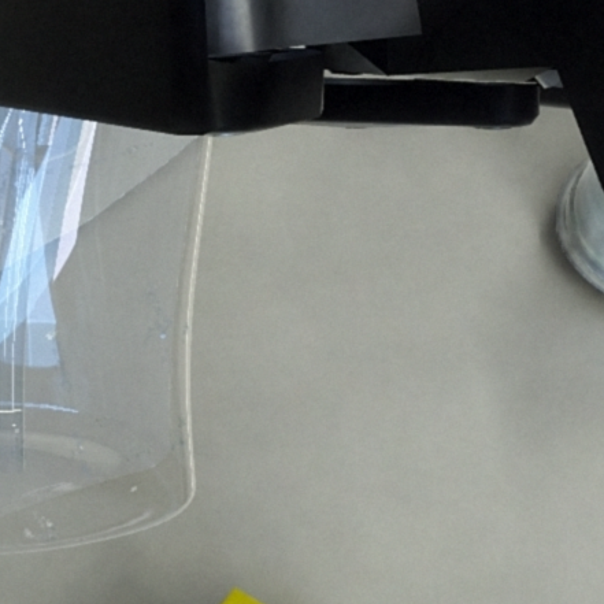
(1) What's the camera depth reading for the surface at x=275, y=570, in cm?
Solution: About 52.2 centimeters.
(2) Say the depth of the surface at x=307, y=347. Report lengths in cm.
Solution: About 55.3 centimeters.
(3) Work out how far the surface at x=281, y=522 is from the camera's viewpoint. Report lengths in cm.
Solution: About 52.9 centimeters.
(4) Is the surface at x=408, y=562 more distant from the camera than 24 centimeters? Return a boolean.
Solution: True
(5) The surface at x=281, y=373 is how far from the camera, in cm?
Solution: About 54.9 centimeters.
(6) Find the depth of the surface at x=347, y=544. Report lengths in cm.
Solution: About 52.7 centimeters.
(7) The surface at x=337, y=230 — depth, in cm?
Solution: About 57.1 centimeters.
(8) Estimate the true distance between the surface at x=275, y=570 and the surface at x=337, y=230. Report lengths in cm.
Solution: About 9.4 centimeters.
